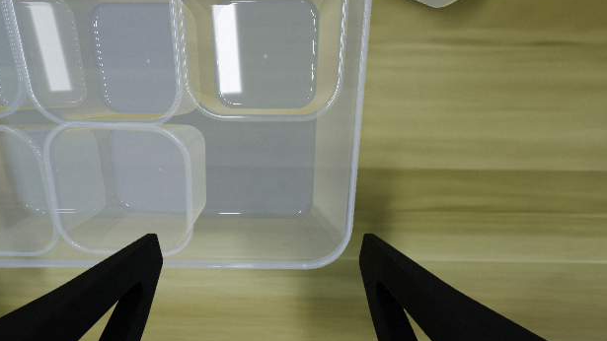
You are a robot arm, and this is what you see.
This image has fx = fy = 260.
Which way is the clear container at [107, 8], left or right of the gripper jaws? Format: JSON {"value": "left"}
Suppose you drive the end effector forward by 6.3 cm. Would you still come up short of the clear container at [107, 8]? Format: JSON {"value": true}
